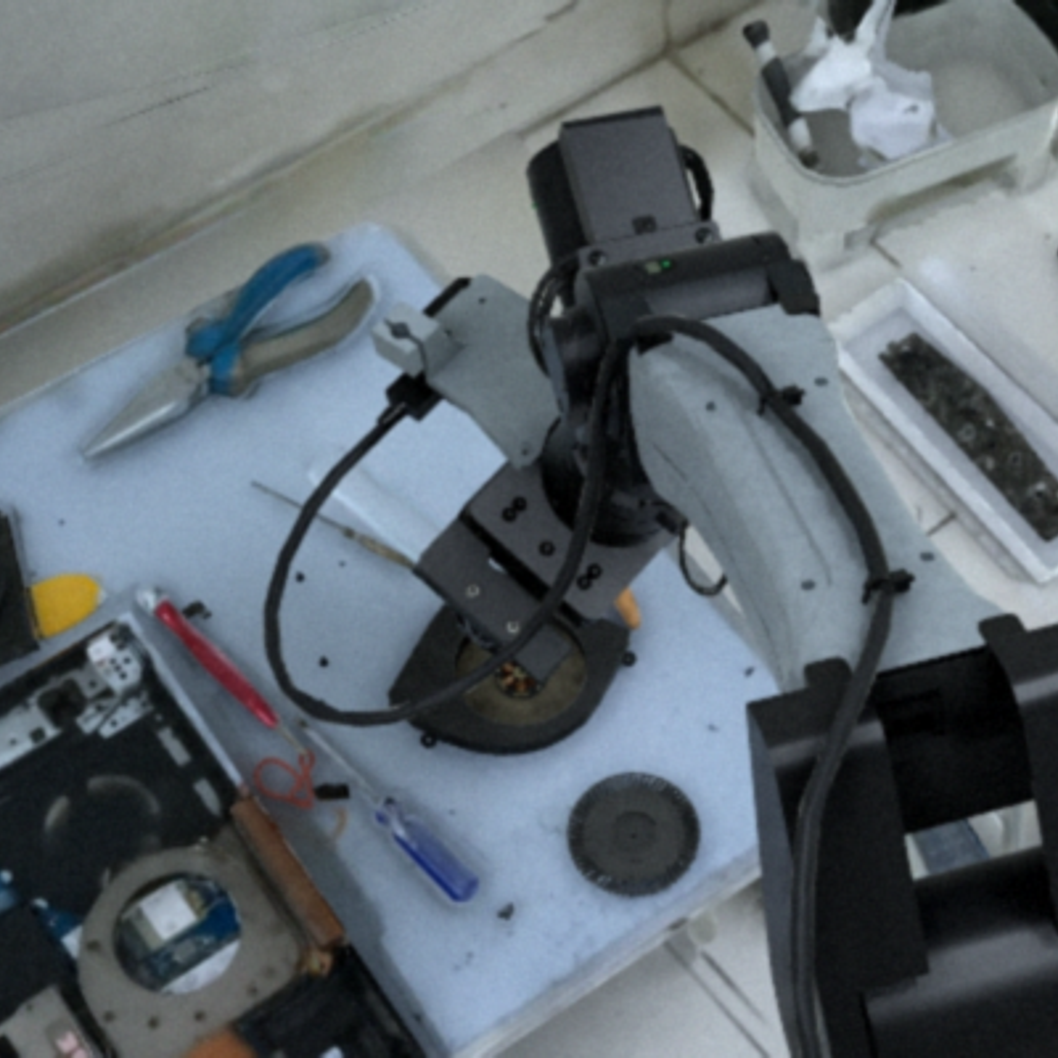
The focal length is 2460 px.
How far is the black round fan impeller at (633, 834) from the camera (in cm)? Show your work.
Real size ≈ 5.9 cm
Edge pixels: (569, 818), (698, 851)
Apparent size = sqrt((698 - 569)^2 + (851 - 818)^2) = 133 px
Distance = focal length * real size / apparent size = 2460 * 5.9 / 133 = 109.1 cm
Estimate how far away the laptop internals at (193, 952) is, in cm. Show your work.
Real size ≈ 9.1 cm
Edge pixels: (80, 952), (304, 952)
Apparent size = 304 - 80 = 224 px
Distance = focal length * real size / apparent size = 2460 * 9.1 / 224 = 99.9 cm
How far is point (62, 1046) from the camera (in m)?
0.986
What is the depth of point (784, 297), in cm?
76.6
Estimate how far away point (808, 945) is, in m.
0.561
